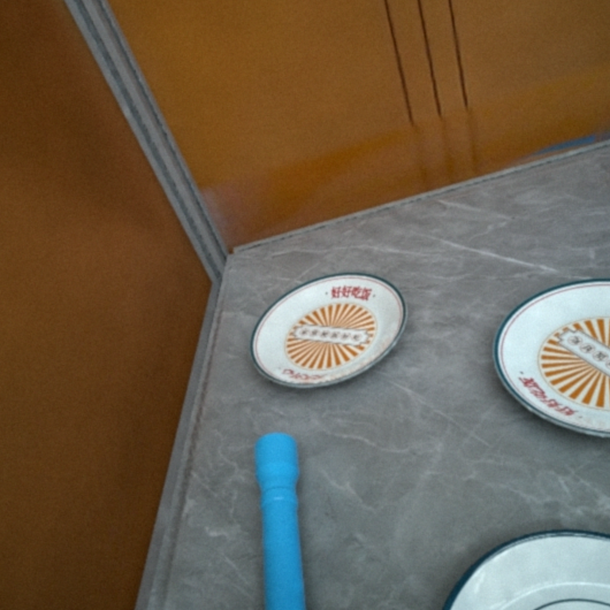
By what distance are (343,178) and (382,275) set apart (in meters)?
0.20

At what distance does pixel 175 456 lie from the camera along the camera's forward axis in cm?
59.8

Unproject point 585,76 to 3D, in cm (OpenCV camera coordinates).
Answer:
(36.2, -29.5, 70.8)

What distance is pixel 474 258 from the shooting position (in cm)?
63.6

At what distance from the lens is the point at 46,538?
1.336ft

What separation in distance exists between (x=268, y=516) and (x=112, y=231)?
349 millimetres

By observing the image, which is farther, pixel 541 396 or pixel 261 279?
pixel 261 279

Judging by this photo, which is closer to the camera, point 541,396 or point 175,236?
point 541,396

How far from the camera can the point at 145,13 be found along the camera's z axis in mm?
662

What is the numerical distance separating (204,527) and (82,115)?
1.461 ft

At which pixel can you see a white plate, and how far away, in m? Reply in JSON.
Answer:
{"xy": [344, 335], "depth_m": 0.597}

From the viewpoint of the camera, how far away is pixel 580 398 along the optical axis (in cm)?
44.7

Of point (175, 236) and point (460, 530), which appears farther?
point (175, 236)

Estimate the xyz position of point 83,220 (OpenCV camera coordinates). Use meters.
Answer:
(-0.224, -0.086, 0.548)

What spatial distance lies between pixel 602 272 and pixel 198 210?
20.32 inches

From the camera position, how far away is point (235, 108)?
0.73m

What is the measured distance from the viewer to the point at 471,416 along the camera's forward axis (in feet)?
1.56

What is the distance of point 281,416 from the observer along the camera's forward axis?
546mm
